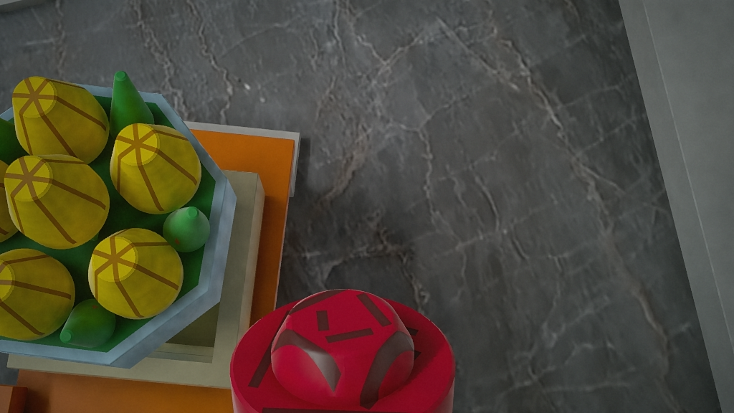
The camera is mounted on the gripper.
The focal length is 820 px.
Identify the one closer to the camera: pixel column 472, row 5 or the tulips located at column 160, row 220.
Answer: The tulips located at column 160, row 220.
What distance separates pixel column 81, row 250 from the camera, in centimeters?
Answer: Around 14.5 cm.
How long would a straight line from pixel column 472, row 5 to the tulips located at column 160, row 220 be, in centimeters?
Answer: Around 16.3 cm.
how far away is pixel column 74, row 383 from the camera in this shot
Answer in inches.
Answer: Around 7.9 in.
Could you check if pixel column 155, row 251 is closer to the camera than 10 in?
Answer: Yes.
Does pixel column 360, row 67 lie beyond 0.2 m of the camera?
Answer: Yes.
